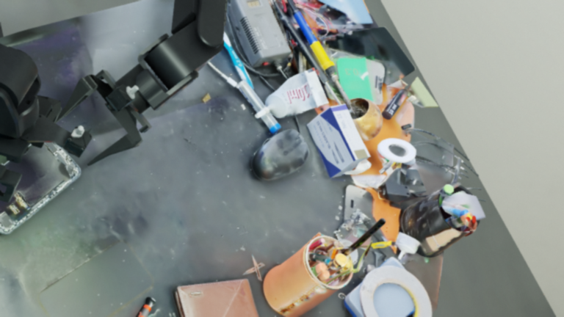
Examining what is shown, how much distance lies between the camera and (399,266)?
7.382 ft

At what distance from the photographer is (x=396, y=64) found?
8.108ft

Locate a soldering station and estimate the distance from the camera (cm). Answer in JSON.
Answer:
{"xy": [263, 29], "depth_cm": 231.6}

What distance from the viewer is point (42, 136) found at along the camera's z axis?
6.160 feet

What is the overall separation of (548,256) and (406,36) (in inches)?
25.27

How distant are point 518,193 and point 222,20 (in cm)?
156.5

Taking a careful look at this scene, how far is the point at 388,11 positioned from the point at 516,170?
20.38 inches

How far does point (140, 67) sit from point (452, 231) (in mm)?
574

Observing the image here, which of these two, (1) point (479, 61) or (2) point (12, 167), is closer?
(2) point (12, 167)

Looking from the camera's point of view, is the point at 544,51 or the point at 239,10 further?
the point at 544,51

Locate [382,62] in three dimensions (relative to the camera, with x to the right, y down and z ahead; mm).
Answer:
(168, -161, 2455)

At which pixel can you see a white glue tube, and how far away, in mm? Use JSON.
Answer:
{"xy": [308, 97], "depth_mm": 2336}

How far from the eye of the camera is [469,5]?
3.429 m

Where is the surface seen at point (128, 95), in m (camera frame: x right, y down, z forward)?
(-0.205, -0.084, 1.952)

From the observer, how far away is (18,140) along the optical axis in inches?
73.87

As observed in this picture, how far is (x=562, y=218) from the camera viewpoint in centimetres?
339.9

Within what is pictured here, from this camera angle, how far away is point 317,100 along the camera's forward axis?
7.571 feet

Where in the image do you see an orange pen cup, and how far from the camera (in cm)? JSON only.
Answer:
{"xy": [308, 291], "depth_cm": 208.2}

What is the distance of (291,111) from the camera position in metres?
2.293

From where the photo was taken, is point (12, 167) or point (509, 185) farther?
point (509, 185)

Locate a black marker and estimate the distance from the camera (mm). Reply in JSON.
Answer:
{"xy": [391, 108], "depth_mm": 2412}
